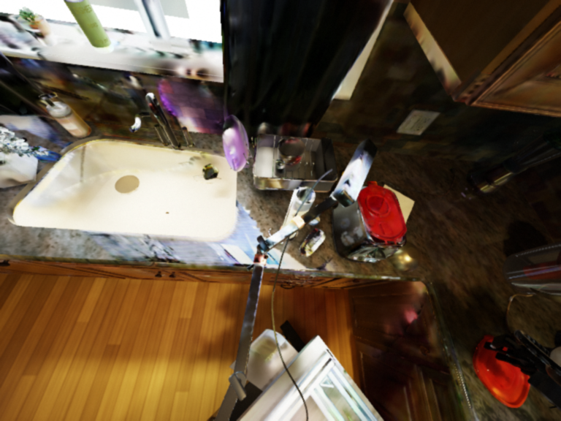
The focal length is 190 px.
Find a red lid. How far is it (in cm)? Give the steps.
Pixel: (378, 207)
Opposite edges: (371, 181), (391, 241)
Span in pixels = sqrt((391 - 371)^2 + (241 - 181)^2) = 63 px
Real span ≈ 20.3 cm
Depth = focal length * real span / span in pixels = 190 * 20.3 / 63 = 61.2 cm
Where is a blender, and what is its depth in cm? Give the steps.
Pixel: (477, 180)
Opposite edges: (493, 165), (501, 186)
Span in pixels = sqrt((501 - 493)^2 + (186 - 165)^2) = 22 px
Real span ≈ 11.1 cm
Depth = focal length * real span / span in pixels = 190 * 11.1 / 22 = 95.9 cm
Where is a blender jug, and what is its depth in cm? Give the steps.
Pixel: (548, 151)
Opposite edges: (536, 129), (536, 165)
Span in pixels = 165 - 129 = 36 px
Real span ≈ 14.1 cm
Depth = focal length * real span / span in pixels = 190 * 14.1 / 36 = 74.4 cm
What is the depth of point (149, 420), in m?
1.107
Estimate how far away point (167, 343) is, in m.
1.274
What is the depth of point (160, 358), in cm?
123.5
